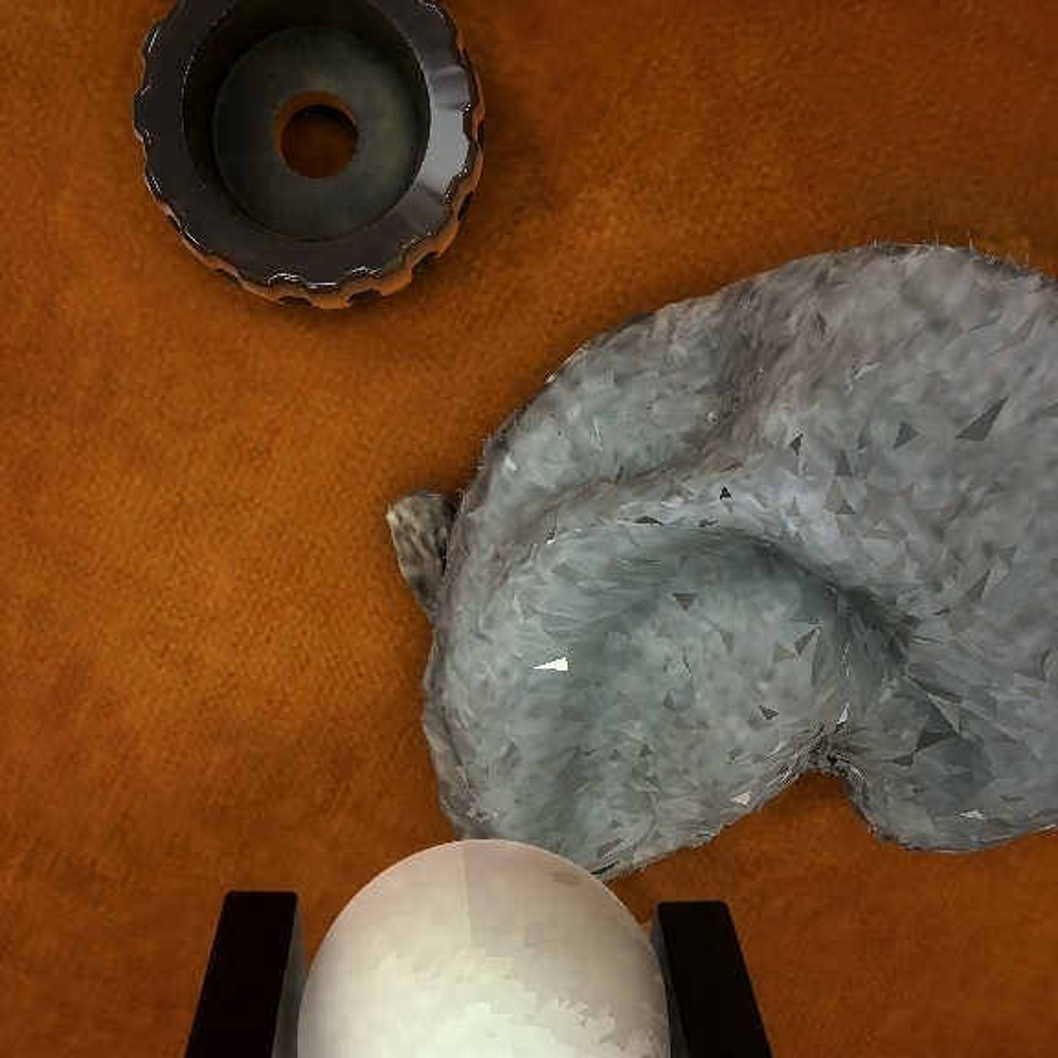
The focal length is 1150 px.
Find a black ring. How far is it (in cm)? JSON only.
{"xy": [362, 221], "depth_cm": 21.2}
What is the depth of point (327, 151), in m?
0.223
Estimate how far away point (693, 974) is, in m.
0.106
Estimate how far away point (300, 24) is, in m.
0.205
